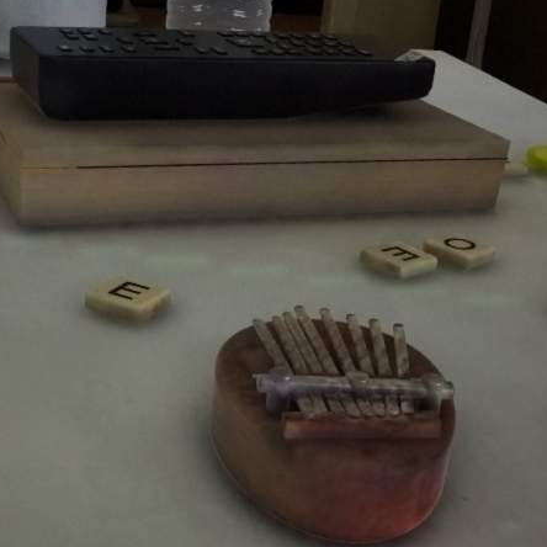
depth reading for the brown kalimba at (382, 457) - 8.7 inches
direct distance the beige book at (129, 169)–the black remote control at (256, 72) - 2.7 inches
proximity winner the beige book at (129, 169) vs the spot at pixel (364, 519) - the spot at pixel (364, 519)
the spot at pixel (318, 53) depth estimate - 17.1 inches
